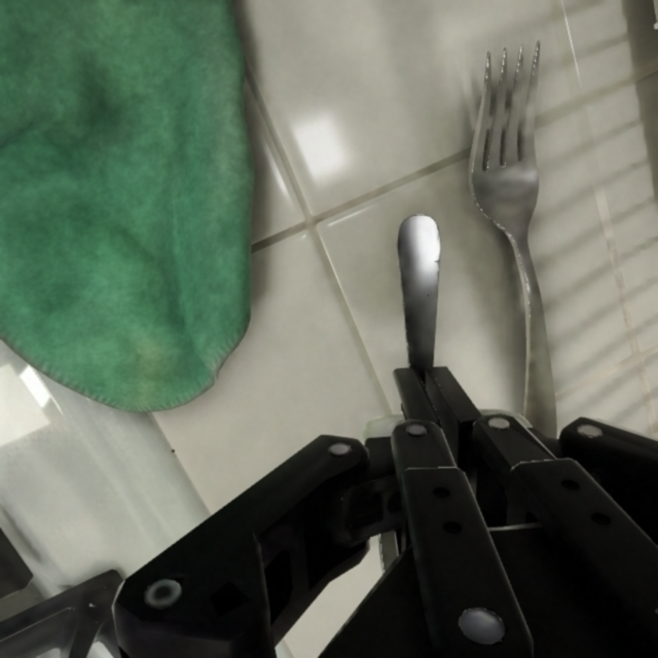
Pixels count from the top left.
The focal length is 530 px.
How far into the scene is the fork at (505, 192), counting from the camera?
7.7 inches
How far into the scene is point (592, 305), counting from the camera?
8.6 inches
How far into the scene is point (576, 83), counting from the camera?
7.7 inches
How far into the scene is point (122, 599), counting from the camera?
3.0 inches
How far into the scene is point (113, 192), counting from the camera?
6.2 inches
How far into the scene is point (544, 211), counting from the camera?
8.0 inches
